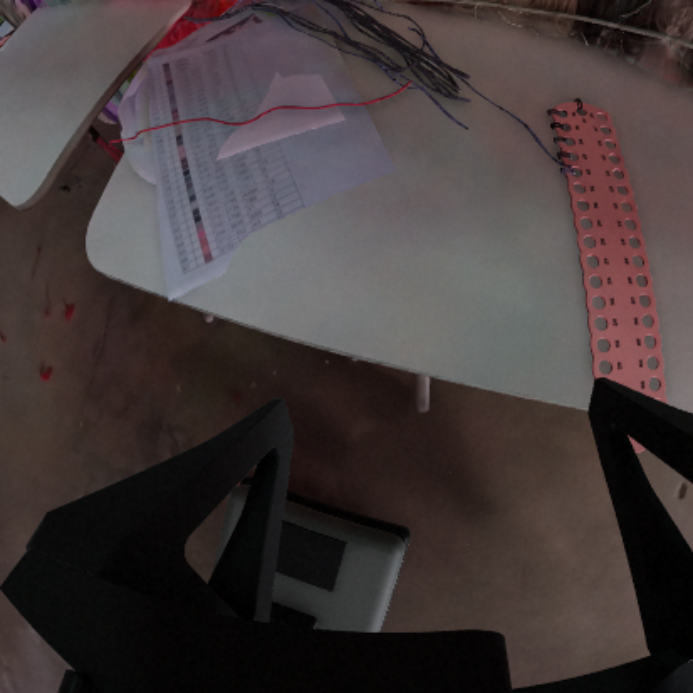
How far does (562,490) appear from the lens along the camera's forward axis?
3.433 feet

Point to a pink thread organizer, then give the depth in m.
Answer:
(609, 237), 0.260 m

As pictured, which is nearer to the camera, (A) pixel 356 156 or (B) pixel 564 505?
(A) pixel 356 156

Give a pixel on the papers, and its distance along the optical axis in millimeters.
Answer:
[136,108], 369 millimeters

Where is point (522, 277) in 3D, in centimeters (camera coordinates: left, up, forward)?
(-12.4, 4.7, 27.2)

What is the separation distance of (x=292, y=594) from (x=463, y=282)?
3.283 ft

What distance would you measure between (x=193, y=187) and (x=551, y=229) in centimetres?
30.2

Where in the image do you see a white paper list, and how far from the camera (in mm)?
(277, 183), 320 mm

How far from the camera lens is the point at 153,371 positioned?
52.80 inches

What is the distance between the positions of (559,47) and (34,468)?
2.070m

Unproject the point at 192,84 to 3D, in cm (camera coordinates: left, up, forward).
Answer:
(17.4, 26.2, 35.6)

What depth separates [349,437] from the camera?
1189 mm

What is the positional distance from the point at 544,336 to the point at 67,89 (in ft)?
2.126

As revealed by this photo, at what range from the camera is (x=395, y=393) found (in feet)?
3.888

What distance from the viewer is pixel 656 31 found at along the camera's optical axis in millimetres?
225

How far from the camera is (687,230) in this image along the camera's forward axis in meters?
0.250

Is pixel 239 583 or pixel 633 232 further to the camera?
pixel 633 232

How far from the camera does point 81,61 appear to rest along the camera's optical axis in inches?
16.62

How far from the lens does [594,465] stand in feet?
3.404

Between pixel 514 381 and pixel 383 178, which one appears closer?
pixel 514 381
